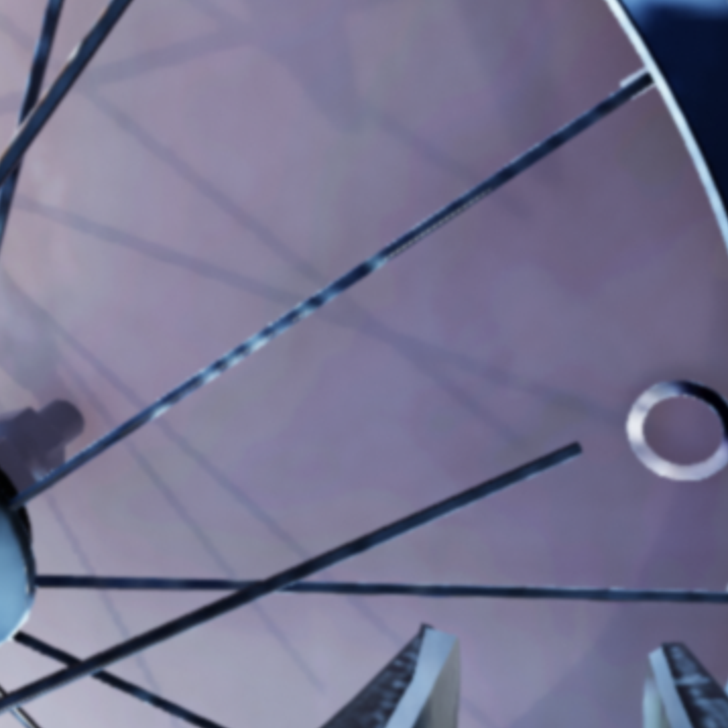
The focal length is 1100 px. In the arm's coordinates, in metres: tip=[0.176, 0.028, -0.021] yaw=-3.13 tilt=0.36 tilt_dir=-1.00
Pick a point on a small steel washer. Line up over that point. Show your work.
Small steel washer: at (688, 387)
Where the gripper would land: (618, 435)
Error right in the picture ~ 0.011 m
Error up in the picture ~ 0.011 m
Picture right, in the arm's axes = (cos(yaw), sin(yaw)) = (cos(-3.13), sin(-3.13)) = (-1.000, -0.012)
Picture up, in the arm's axes = (-sin(yaw), cos(yaw)) = (0.012, -1.000)
Move = error right * picture right + error up * picture up = 0.011 * (-1.000, -0.012) + 0.011 * (0.012, -1.000) = (-0.011, -0.011) m
Goal = tip + move = (0.176, 0.028) + (-0.011, -0.011) = (0.165, 0.017) m
Length of the move = sqrt((-0.011)**2 + (-0.011)**2) = 0.016 m
Lined up to begin with (within 0.02 m)? 0.016 < 0.02, so yes
